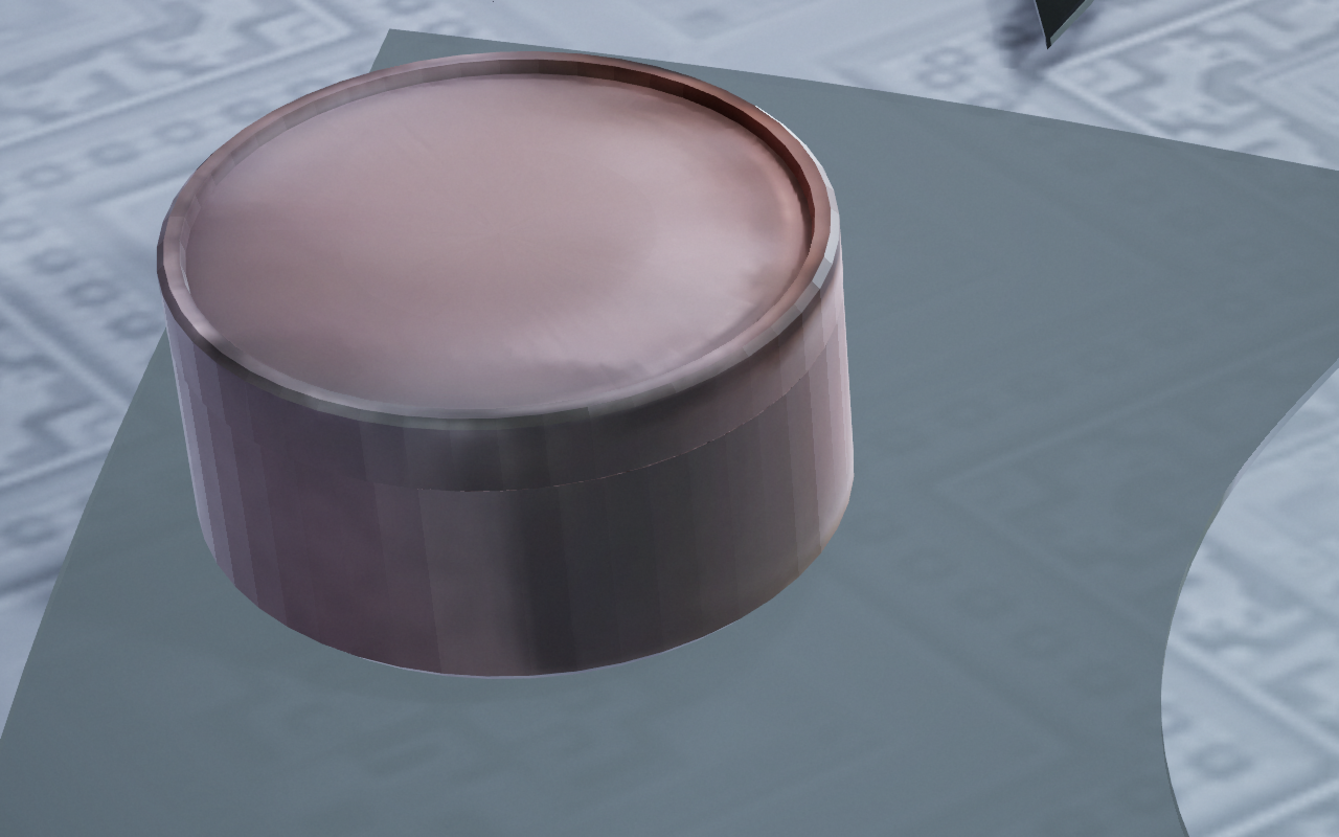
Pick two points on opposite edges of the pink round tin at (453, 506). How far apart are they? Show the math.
True span ≈ 8.4 cm
Opposite edges: (201, 529), (853, 472)
Span in the image = √((853 - 201)² + (529 - 472)²) = 654 px
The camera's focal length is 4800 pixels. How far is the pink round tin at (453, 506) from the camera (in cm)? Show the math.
Distance = focal length · true span / span in the image = 4800 · 8.4 / 654 = 61.7 cm
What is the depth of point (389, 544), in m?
0.590
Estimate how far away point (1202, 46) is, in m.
0.735
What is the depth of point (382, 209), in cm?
62.0
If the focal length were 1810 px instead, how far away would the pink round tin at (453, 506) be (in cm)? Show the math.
Distance = focal length · true span / span in the image = 1810 · 8.4 / 654 = 23.2 cm
